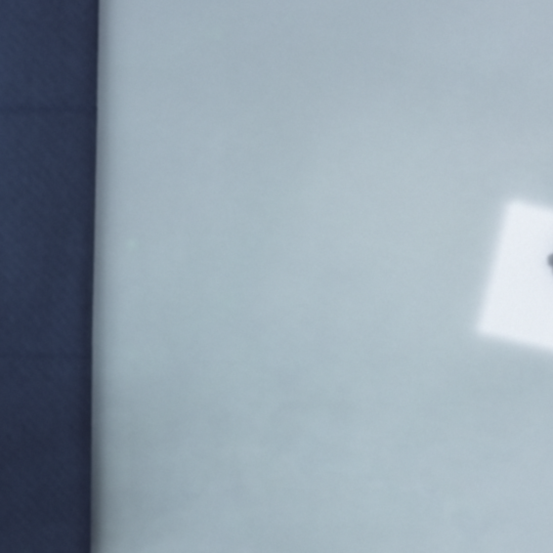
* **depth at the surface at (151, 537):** 0.180 meters
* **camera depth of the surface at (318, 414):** 0.187 meters
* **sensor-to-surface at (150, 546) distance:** 0.180 meters
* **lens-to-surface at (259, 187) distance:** 0.191 meters
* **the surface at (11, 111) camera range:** 0.183 meters
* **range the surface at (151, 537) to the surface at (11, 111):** 0.155 meters
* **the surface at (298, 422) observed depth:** 0.187 meters
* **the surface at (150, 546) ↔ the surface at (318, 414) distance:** 0.074 meters
